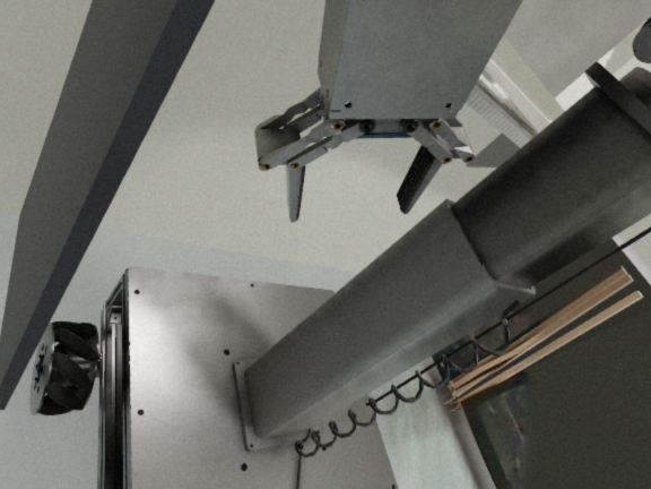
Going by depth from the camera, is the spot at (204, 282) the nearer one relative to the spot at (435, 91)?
No.
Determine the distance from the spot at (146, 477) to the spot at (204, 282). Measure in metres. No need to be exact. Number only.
0.39
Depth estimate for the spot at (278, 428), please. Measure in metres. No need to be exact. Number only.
0.73
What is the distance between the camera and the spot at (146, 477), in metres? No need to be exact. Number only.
0.63
